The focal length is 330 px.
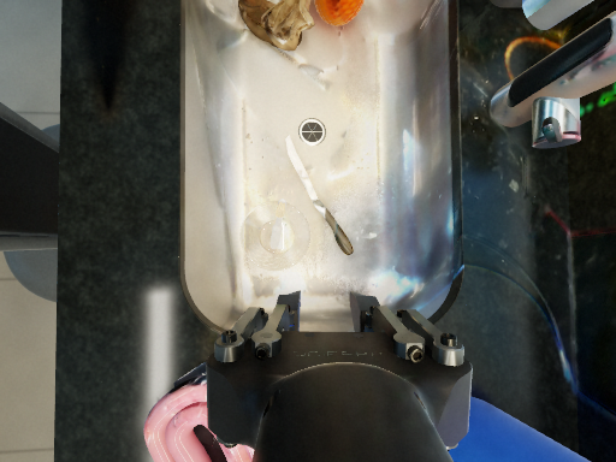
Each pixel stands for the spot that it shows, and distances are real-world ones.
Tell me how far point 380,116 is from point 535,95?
0.792ft

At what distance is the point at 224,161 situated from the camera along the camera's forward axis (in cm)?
51.2

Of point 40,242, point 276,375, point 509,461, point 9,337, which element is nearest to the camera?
point 276,375

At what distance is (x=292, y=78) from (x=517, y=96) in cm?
32.6

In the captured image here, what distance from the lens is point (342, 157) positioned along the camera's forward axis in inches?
21.31

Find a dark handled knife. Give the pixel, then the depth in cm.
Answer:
(339, 234), 52.4 cm

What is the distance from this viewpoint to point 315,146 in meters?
0.538

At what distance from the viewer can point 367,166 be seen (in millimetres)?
544

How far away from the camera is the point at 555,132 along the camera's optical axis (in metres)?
0.294

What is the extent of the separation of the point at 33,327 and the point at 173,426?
1187 millimetres

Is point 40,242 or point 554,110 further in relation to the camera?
point 40,242

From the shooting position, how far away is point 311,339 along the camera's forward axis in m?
0.133

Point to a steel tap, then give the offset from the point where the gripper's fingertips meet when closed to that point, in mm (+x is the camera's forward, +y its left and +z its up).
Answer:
(558, 99), offset (94, -236, 175)

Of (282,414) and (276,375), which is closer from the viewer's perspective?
(282,414)

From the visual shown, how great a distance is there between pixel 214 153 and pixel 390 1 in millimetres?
384

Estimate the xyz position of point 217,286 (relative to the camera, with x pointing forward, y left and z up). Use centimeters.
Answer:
(48.6, 13.3, -8.2)

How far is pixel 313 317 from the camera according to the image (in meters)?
0.473

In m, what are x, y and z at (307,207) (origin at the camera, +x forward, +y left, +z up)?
(0.533, 0.001, 0.038)

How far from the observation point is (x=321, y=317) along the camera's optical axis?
47.3cm
